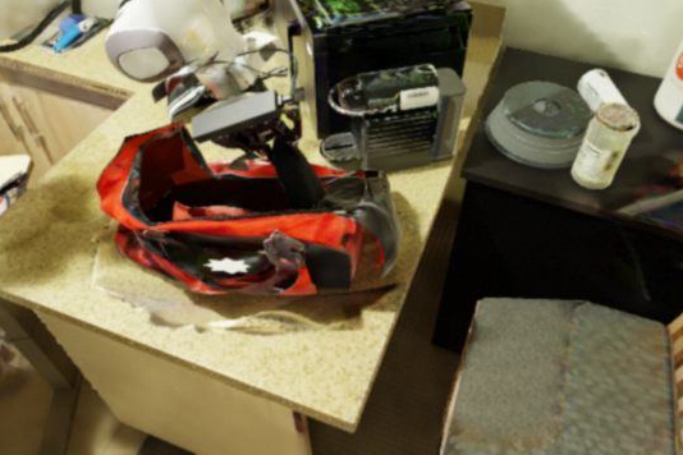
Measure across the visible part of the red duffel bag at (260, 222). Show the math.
True size: about 52.9 cm
Endpoints: (96, 182), (397, 257)
Size in the image = sqrt((397 - 96)^2 + (257 - 182)^2) = 310 px
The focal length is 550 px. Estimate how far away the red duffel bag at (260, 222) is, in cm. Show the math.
Depth = focal length * true size / size in the image = 550 * 52.9 / 310 = 93.9 cm
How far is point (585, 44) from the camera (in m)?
1.61
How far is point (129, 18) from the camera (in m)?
0.73
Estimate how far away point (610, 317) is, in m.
1.23
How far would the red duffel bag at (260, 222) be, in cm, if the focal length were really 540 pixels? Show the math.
Depth = focal length * true size / size in the image = 540 * 52.9 / 310 = 92.1 cm
